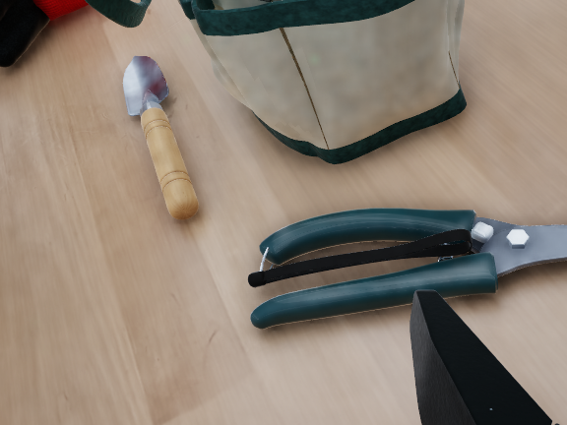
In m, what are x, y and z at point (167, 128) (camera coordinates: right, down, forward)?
(-0.069, -0.050, 0.391)

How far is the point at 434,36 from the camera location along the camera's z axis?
0.29 meters

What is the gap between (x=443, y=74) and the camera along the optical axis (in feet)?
1.05

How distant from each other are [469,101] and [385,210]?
3.80 inches

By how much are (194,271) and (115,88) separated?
0.19m

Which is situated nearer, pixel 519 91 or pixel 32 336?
pixel 32 336

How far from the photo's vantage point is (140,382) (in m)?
0.30

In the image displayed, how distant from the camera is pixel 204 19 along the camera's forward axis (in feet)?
0.94

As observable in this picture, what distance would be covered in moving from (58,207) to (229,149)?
10.8cm

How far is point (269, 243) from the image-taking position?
314mm

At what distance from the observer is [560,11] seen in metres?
0.39

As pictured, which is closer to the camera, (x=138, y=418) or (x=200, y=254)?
(x=138, y=418)

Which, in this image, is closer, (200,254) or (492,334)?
(492,334)

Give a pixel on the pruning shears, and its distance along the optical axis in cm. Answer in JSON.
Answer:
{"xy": [395, 223], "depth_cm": 30.2}

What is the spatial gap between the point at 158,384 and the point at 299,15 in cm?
17.2

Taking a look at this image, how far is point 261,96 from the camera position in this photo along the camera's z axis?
31.7cm

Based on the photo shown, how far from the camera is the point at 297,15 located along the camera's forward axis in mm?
271

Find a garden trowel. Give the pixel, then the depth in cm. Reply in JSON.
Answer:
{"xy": [139, 75], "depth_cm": 45.6}

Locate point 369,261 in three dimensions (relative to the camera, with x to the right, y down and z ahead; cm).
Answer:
(3.8, 2.1, 28.6)
